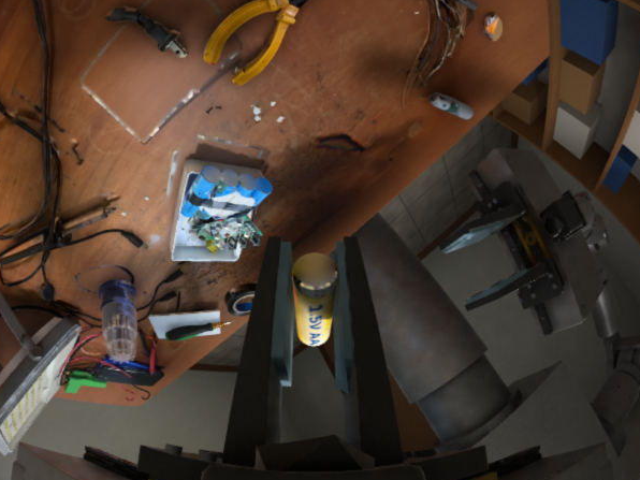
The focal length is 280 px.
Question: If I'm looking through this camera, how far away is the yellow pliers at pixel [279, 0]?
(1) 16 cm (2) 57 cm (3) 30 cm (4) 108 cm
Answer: 1

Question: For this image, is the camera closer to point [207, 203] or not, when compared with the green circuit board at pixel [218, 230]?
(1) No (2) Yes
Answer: 2

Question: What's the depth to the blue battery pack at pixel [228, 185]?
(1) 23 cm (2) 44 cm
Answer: 1

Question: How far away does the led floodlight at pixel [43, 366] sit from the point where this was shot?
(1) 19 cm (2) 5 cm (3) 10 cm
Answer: 1

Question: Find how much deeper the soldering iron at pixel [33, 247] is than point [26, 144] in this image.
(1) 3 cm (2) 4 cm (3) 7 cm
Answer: 2

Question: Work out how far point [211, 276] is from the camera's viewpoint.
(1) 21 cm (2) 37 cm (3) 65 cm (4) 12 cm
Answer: 2

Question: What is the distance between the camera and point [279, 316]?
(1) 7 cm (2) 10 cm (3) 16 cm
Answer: 1

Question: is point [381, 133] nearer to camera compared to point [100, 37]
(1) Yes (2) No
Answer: 2

